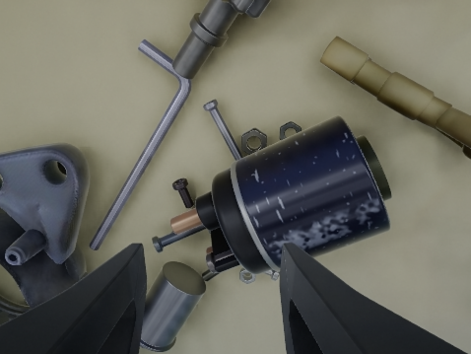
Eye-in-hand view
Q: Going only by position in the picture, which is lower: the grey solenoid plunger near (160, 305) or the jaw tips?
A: the grey solenoid plunger near (160, 305)
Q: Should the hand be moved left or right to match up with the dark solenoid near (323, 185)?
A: right
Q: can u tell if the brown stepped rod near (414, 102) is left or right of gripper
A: right
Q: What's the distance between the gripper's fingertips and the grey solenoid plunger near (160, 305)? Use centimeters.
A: around 10 centimeters
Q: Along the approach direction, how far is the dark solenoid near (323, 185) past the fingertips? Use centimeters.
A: around 4 centimeters
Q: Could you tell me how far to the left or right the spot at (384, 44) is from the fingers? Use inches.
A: right: 3 inches
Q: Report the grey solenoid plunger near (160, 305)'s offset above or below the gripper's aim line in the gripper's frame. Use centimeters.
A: down: 7 centimeters
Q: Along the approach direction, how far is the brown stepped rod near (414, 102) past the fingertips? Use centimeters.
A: around 6 centimeters
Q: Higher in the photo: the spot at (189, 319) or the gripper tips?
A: the gripper tips
